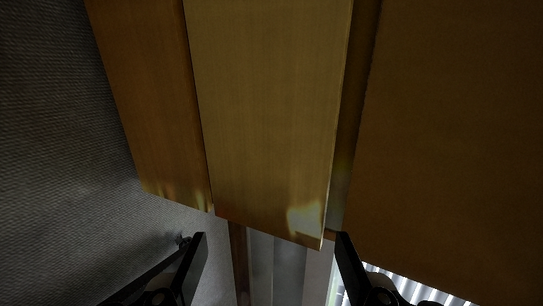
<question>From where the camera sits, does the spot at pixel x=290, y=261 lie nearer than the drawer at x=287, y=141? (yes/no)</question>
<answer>no</answer>
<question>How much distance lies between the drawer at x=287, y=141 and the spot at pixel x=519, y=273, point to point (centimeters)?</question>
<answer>~26 cm</answer>
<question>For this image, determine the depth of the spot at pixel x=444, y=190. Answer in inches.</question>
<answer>Looks like 8 in.</answer>
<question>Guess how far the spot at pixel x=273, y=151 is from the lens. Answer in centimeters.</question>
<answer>27 cm or so.</answer>
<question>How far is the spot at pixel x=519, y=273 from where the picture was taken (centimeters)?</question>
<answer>The spot at pixel x=519, y=273 sits about 19 cm away.</answer>
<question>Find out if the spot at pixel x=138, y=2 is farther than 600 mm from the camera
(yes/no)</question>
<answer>no</answer>
